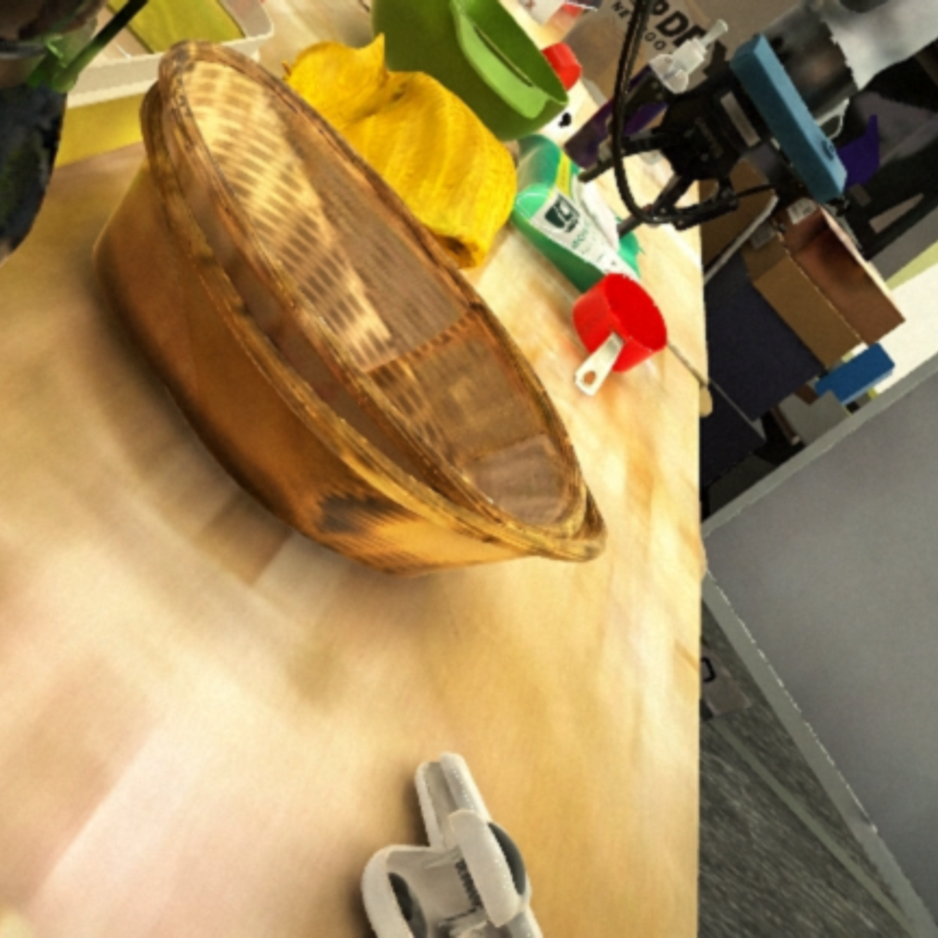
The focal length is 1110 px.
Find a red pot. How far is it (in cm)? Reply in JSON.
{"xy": [637, 337], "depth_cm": 88.8}
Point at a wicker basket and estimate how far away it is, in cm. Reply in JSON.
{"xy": [420, 530], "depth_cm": 38.5}
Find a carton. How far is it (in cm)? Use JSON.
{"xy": [865, 300], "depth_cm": 268.8}
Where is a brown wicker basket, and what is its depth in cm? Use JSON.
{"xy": [237, 172], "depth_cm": 44.3}
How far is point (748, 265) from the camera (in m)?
2.809
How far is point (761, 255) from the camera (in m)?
2.795
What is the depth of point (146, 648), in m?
0.321
